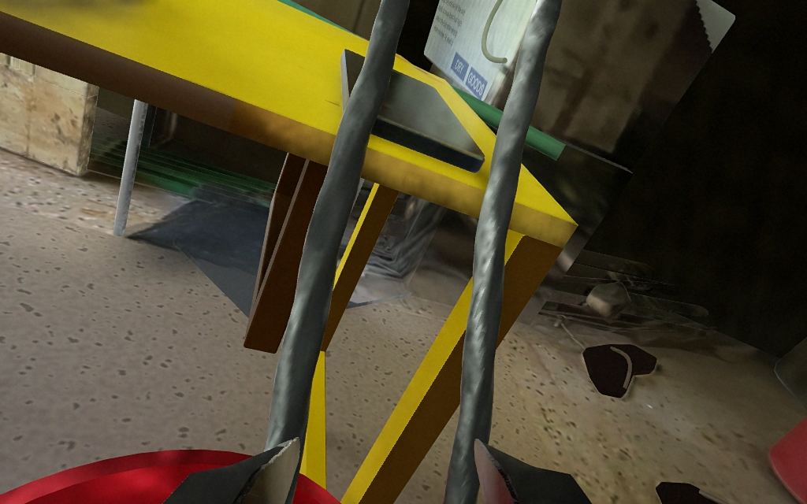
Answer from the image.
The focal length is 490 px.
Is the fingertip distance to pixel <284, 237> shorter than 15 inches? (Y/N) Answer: Y.
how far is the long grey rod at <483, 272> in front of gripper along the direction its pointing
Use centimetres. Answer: Still 8.8 centimetres.
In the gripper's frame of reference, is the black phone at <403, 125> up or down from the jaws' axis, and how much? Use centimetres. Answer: You'd move 10.4 centimetres up.
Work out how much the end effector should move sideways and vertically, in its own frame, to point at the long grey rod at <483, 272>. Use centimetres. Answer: You'd move 3.7 centimetres right and 3.8 centimetres up.
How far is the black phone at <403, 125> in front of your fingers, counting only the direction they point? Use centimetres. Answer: Roughly 11.2 centimetres.
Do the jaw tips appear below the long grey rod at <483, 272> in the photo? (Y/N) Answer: Y.
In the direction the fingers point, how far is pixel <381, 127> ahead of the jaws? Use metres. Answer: Roughly 0.109 metres ahead of the tips.
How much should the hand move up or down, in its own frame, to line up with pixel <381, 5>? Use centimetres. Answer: It's 16.0 centimetres up in the gripper's frame.
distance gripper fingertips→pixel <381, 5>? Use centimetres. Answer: Pixel <381, 5> is 19.5 centimetres away.
